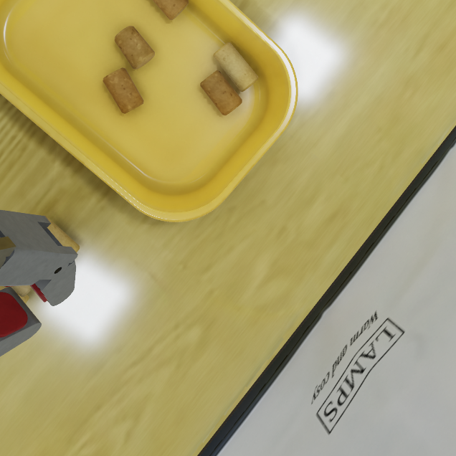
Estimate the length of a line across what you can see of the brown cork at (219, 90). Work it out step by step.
True span ≈ 3.5 cm
Opposite edges: (208, 76), (234, 109)
Span in the image = √((234 − 208)² + (109 − 76)²) = 42 px
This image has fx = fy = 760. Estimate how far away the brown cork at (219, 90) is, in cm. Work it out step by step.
Distance = focal length × true span / span in the image = 760 × 3.5 / 42 = 63.3 cm
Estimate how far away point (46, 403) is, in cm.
63.1
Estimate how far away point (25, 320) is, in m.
0.508
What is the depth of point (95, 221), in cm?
63.5
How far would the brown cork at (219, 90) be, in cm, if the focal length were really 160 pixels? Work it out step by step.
Distance = focal length × true span / span in the image = 160 × 3.5 / 42 = 13.3 cm
